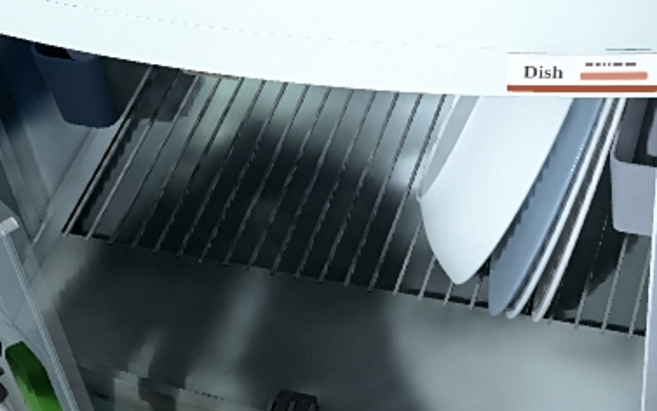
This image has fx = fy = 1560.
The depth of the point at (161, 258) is 109 centimeters.
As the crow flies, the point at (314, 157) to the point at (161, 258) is 16 centimeters.
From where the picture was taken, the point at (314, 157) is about 118 centimeters away.
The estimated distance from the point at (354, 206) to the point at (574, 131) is 28 centimeters.
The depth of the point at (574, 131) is 90 centimeters.
